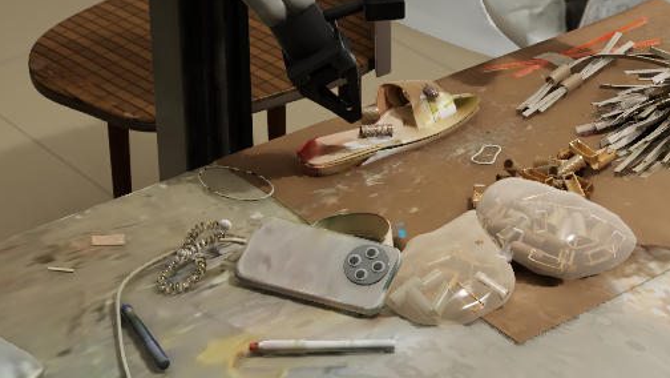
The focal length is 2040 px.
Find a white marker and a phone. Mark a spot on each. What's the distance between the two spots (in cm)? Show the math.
White marker: pixel (388, 344), depth: about 187.7 cm
Phone: pixel (360, 282), depth: about 194.5 cm
Difference across the image: about 5.4 cm
Depth difference = 194.5 - 187.7 = 6.8 cm
Straight-line distance = sqrt(difference across the image^2 + depth difference^2) = sqrt(5.4^2 + 6.8^2) = 8.7 cm
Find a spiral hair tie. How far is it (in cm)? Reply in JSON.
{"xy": [225, 226], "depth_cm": 203.9}
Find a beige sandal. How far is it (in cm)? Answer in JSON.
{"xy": [428, 104], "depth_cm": 226.6}
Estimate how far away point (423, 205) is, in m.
2.12
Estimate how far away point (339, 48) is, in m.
2.10
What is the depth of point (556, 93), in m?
2.33
